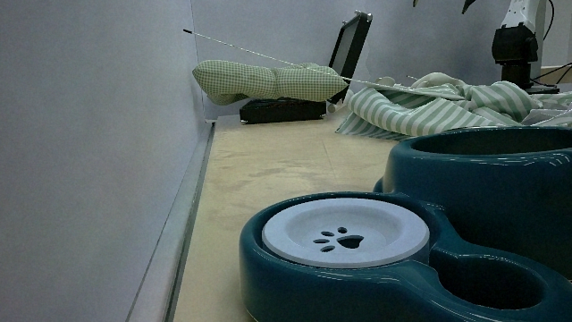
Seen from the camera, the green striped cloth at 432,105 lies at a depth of 56.1 cm.
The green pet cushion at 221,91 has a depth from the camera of 82.5 cm.
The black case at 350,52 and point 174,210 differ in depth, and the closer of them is point 174,210.
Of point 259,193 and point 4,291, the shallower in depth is point 4,291.
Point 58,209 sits 15.5 cm from the camera.
